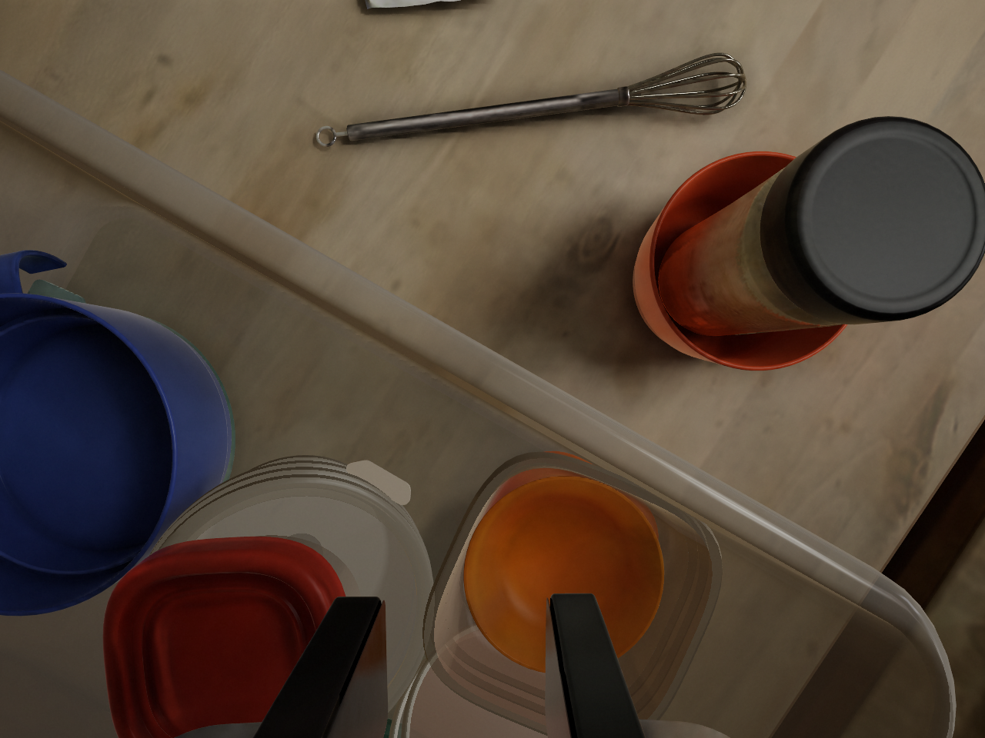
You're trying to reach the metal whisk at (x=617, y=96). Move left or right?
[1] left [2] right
[2]
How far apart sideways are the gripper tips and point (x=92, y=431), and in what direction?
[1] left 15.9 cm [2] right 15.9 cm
[1]
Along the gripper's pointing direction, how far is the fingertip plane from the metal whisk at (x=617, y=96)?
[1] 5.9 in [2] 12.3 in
[1]
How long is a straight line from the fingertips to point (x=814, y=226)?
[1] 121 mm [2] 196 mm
[1]
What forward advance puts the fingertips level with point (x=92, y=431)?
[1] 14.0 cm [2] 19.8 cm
[1]
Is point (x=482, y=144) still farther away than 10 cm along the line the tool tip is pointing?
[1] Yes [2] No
[1]
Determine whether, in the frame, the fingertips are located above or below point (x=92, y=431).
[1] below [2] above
[1]
